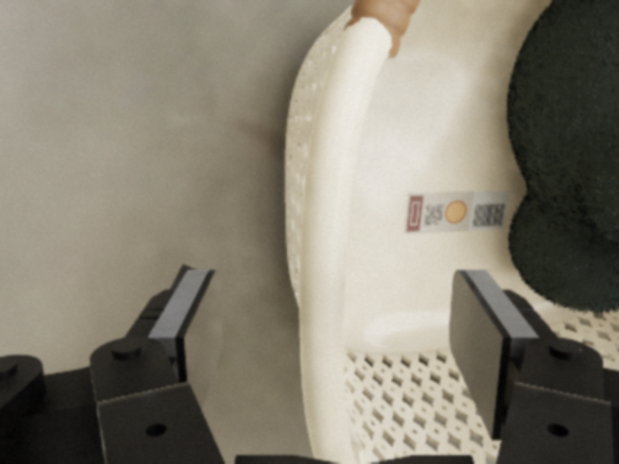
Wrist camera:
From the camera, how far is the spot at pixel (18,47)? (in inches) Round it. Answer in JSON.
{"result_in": 8}
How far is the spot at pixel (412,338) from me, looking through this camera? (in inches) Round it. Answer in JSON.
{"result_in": 12}
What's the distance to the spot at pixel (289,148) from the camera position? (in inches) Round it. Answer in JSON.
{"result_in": 9}
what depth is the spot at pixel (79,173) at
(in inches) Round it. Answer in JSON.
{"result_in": 9}
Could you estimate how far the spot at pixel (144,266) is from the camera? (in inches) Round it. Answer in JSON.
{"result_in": 10}
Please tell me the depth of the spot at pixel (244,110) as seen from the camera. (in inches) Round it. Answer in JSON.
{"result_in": 10}
